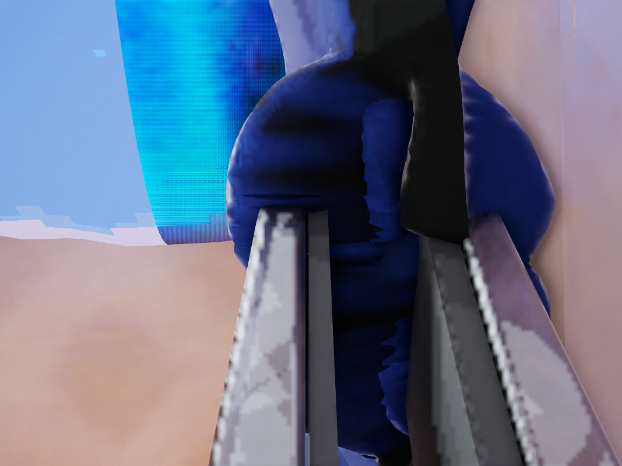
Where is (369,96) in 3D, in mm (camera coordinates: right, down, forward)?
(6, -14, 90)

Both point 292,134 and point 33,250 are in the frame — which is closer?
point 292,134

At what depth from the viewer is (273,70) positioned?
0.171m

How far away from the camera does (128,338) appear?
1.282ft

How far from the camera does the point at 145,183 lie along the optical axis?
189 mm

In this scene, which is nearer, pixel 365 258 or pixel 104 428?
pixel 365 258

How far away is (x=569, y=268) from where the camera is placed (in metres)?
0.100

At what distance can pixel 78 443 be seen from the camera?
394 millimetres

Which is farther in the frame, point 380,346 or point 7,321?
point 7,321

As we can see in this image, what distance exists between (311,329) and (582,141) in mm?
43

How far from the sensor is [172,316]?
0.391 meters

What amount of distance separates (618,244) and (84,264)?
316 millimetres

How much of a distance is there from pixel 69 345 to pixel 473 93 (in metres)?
0.332

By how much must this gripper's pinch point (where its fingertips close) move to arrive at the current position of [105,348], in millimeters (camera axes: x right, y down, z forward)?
(-98, 46, 283)

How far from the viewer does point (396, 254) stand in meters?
0.095

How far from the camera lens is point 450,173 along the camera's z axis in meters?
0.085

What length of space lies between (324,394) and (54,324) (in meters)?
0.341

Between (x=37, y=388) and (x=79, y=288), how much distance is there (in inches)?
1.92

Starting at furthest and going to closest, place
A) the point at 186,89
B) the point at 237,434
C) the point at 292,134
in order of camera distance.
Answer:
the point at 186,89, the point at 292,134, the point at 237,434

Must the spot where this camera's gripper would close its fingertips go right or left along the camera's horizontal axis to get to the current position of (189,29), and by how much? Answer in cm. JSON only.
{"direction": "left", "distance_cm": 2.9}

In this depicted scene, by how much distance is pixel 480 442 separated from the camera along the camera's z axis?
63 millimetres

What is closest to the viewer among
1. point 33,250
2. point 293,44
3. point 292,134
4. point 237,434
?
point 237,434

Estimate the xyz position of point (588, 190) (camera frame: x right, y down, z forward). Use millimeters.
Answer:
(31, -5, 99)

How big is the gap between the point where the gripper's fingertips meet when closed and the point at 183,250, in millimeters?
288

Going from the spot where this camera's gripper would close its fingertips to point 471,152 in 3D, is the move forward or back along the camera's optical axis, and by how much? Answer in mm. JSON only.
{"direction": "back", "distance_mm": 20}

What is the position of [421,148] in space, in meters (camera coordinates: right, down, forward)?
(0.011, -0.008, 0.086)

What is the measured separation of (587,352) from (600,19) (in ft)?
0.123
